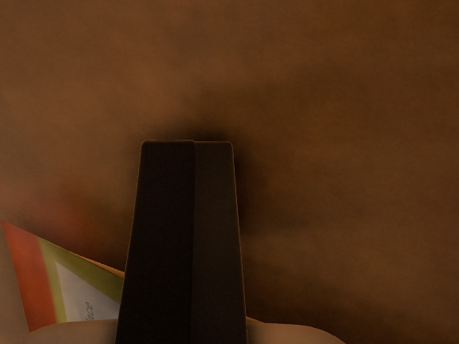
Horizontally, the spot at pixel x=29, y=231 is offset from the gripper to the left.
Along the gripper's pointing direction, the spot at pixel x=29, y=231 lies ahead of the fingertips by 19 millimetres.
